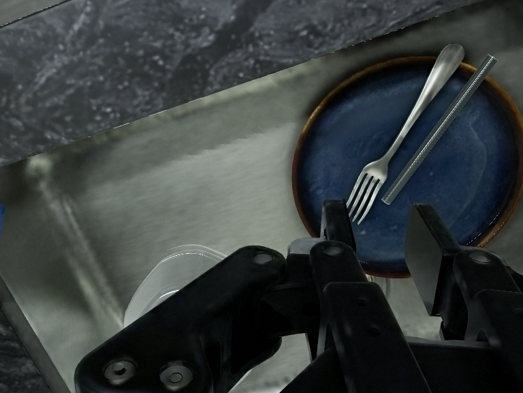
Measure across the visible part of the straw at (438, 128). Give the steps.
True size ≈ 16.0 cm
Edges: (384, 202), (493, 56)
Size in the image = √((493 − 384)² + (202 − 56)²) = 182 px
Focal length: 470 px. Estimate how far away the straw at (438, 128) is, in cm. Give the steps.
Distance from the camera = focal length × true size ÷ size in the image = 470 × 16.0 ÷ 182 = 41.3 cm
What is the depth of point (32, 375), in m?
0.42
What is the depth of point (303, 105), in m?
0.46
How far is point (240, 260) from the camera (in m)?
0.12
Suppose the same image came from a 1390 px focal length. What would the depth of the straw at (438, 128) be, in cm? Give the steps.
Distance from the camera = focal length × true size ÷ size in the image = 1390 × 16.0 ÷ 182 = 122.2 cm
